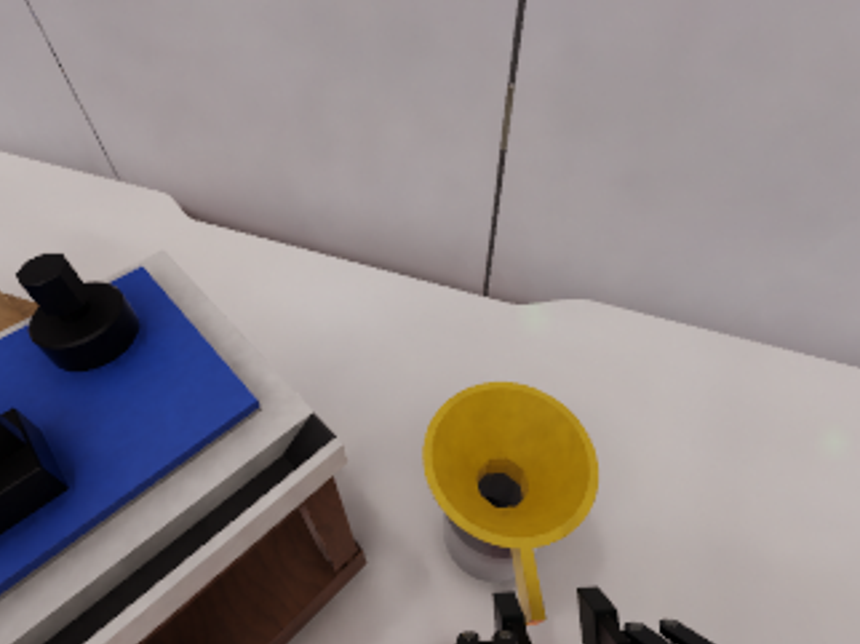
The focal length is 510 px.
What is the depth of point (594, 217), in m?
0.35
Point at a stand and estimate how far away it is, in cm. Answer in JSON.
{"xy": [164, 586], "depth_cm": 14.4}
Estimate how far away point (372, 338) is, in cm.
37.9
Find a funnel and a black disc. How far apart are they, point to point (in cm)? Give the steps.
Funnel: at (500, 412), depth ≈ 24.1 cm
Black disc: at (108, 319), depth ≈ 18.1 cm
Difference across the image ≈ 15.7 cm
Depth difference = 24.1 − 18.1 = 6.0 cm
Distance = √(difference across the image² + depth difference²) = √(15.7² + 6.0²) = 16.8 cm
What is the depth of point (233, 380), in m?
0.18
